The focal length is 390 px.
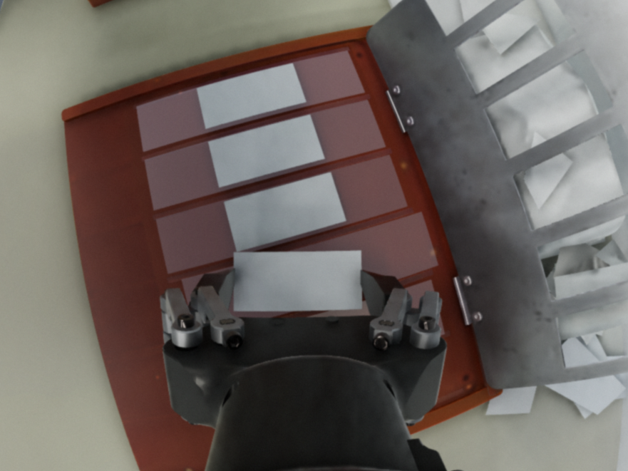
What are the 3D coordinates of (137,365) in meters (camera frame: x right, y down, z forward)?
(-0.120, 0.093, 0.242)

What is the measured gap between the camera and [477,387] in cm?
25.6

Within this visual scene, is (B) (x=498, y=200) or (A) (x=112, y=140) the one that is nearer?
(B) (x=498, y=200)

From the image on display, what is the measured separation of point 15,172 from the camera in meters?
0.265

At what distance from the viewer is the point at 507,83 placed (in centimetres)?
20.4

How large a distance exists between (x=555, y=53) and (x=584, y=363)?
0.817ft

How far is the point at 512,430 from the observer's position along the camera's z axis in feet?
0.873

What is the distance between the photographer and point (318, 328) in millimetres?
134

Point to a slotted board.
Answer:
[492,344]

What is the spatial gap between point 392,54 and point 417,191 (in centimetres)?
10.2

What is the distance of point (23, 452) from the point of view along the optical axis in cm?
23.4

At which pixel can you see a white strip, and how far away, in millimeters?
(291, 270), 229 millimeters

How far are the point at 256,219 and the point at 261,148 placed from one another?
50 millimetres

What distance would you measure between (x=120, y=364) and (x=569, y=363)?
0.350 meters

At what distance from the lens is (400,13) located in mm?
247

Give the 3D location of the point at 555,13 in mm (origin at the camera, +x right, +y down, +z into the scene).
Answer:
(252, -214, 297)

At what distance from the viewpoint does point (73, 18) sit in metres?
0.287

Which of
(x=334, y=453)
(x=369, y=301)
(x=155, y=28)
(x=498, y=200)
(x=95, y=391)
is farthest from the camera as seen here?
(x=155, y=28)

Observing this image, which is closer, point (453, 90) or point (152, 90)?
point (453, 90)
